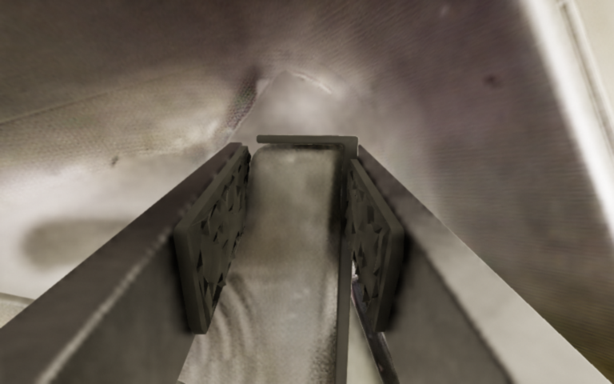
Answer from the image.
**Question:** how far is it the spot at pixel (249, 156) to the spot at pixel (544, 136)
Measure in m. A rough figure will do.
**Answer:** about 0.11m

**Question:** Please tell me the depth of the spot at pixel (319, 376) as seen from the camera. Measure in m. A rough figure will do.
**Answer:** about 0.09m

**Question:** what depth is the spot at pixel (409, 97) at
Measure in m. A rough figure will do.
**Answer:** about 0.15m

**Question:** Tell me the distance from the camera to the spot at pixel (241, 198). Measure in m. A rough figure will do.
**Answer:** about 0.08m

